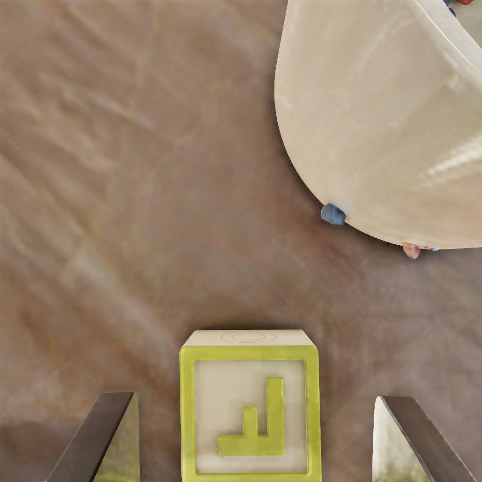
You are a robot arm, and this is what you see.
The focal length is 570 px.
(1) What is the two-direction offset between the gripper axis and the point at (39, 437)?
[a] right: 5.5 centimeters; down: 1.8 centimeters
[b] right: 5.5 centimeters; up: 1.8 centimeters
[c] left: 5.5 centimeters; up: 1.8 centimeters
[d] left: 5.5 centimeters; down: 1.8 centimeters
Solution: [d]
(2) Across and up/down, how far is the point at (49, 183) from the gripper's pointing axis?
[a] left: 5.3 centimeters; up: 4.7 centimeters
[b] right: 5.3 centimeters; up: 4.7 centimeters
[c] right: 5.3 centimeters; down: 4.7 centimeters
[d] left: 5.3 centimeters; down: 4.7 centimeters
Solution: [a]
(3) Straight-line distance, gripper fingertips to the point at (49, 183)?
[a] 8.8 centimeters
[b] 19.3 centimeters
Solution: [a]
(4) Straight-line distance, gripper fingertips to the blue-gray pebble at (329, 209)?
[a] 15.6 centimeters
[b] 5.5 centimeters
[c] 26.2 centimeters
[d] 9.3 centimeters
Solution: [b]
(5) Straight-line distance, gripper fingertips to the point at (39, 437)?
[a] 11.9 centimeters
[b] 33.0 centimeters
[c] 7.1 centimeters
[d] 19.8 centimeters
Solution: [c]
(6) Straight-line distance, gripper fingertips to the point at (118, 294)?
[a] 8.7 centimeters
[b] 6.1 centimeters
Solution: [b]
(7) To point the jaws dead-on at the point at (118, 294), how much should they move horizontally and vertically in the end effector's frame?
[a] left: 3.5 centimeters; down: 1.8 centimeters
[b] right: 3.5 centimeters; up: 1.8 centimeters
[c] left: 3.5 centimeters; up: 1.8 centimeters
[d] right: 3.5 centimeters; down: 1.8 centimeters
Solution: [c]
